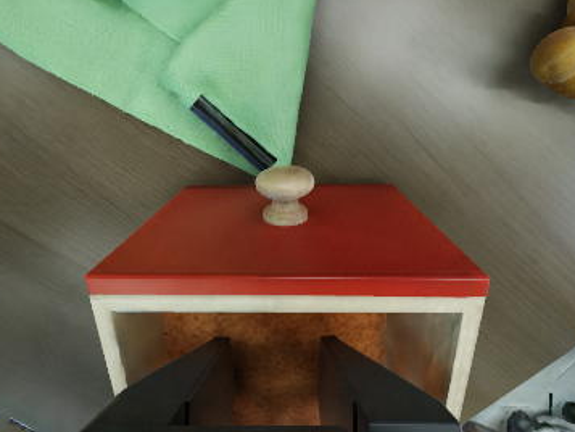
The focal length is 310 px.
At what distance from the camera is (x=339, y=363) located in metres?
0.10

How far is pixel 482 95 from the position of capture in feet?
0.51

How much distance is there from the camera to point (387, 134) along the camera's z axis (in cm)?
16.4

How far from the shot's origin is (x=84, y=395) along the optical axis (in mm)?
241

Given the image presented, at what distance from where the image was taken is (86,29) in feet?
0.48

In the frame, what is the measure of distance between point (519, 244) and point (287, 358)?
0.15 metres

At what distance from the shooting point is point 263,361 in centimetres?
12.6

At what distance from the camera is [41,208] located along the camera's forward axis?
0.18 metres

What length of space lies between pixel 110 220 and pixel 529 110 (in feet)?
0.78

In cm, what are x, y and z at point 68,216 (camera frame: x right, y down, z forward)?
(-13.2, 0.0, 18.7)

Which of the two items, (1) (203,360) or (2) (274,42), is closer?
(1) (203,360)

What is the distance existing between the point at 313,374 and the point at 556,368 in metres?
1.47

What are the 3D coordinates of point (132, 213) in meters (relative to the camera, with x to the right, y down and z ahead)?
(-0.092, -0.002, 0.185)

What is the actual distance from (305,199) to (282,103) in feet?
0.15

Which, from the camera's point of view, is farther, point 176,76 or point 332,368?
point 176,76

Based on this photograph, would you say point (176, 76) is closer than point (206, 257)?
No

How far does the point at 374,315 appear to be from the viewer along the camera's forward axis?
0.13m
